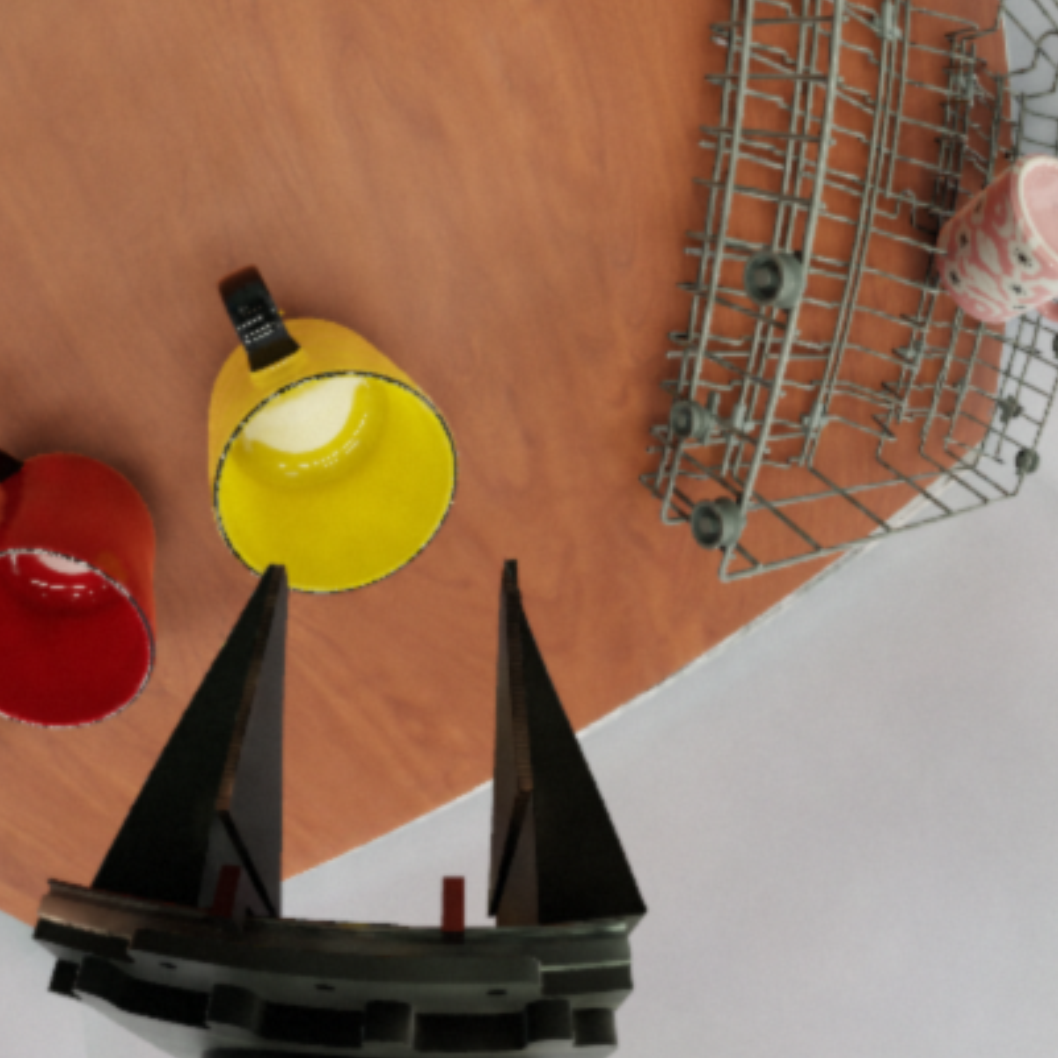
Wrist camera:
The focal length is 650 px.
Query: What does the yellow cup @ x=333, y=505 measure across?
Result: It measures about 84 mm.
Query: Identify the one closer to the camera: the grey wire dish rack or the red cup @ x=43, y=547.
Result: It looks like the red cup is nearer.
Query: How far back from the lens is the yellow cup @ x=333, y=505?
Result: 285 mm.
